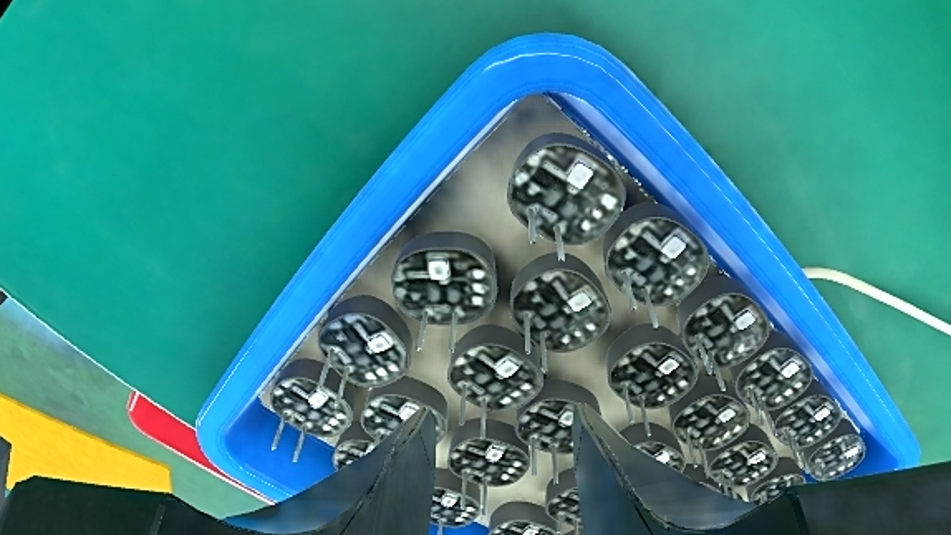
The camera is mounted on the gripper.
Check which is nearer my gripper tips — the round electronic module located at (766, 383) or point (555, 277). Should be point (555, 277).
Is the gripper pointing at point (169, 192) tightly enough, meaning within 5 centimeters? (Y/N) N.
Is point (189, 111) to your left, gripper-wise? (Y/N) Y.
